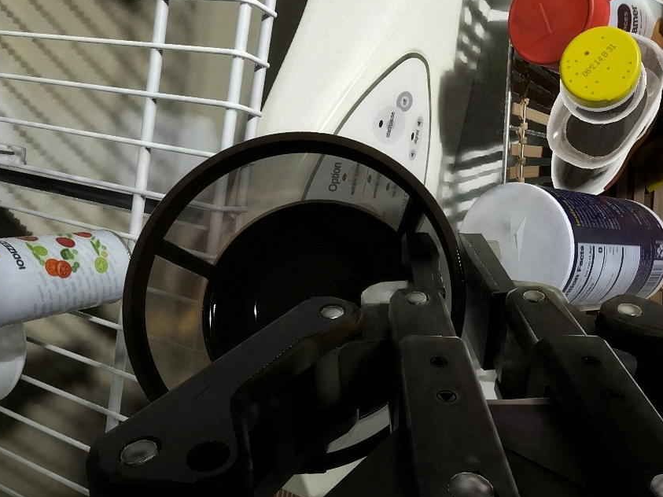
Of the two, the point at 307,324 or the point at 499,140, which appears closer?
the point at 307,324

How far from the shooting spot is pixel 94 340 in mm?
680

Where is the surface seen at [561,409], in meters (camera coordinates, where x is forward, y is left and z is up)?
(0.095, -0.037, -0.026)

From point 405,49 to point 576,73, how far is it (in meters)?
0.234

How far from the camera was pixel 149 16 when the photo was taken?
2.157 ft

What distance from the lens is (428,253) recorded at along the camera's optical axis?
15.1 centimetres

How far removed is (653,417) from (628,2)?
38.3 cm

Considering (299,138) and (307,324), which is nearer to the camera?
(307,324)

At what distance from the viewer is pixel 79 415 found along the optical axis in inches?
26.83

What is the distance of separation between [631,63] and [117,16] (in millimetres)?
530

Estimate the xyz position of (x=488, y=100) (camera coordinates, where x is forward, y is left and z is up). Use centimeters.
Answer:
(53.8, -14.4, 13.6)

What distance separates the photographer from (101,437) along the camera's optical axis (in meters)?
0.087

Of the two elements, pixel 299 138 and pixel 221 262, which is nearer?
pixel 299 138

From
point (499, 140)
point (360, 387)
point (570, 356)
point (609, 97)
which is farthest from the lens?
point (499, 140)

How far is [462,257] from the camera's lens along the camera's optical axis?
15.5 cm

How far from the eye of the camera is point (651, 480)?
0.072m

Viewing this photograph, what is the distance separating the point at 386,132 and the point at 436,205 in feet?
1.137

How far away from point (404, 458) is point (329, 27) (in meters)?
0.462

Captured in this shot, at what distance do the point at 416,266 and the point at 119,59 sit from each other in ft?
1.911

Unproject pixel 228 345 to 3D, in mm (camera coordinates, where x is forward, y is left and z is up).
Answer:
(201, 35, -33)

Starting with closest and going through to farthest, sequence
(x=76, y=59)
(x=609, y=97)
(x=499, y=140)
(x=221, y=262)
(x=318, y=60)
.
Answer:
(x=221, y=262), (x=609, y=97), (x=318, y=60), (x=499, y=140), (x=76, y=59)

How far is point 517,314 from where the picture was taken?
11.8cm

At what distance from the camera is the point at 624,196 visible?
48.1 centimetres
